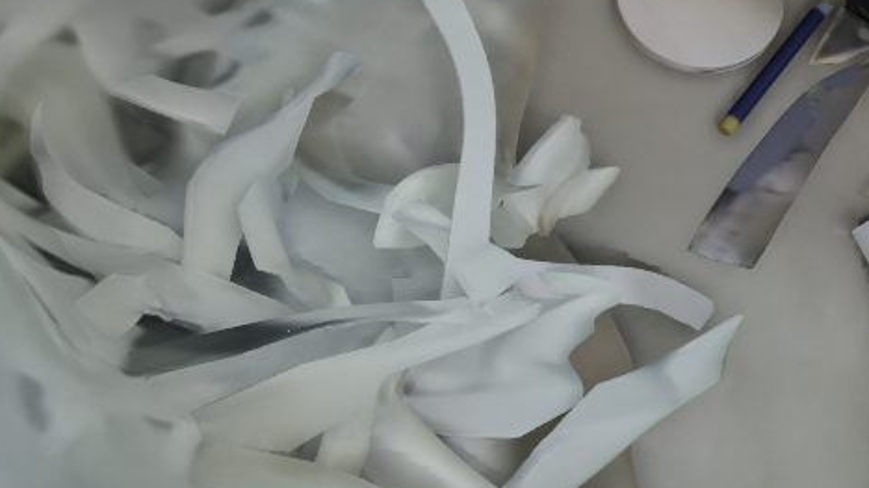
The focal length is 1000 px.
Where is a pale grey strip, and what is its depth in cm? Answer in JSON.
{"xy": [782, 149], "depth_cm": 45.6}
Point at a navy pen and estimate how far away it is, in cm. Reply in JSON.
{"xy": [752, 93], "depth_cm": 46.1}
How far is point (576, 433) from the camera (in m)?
0.354
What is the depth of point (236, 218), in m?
0.396
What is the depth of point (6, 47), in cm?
42.9
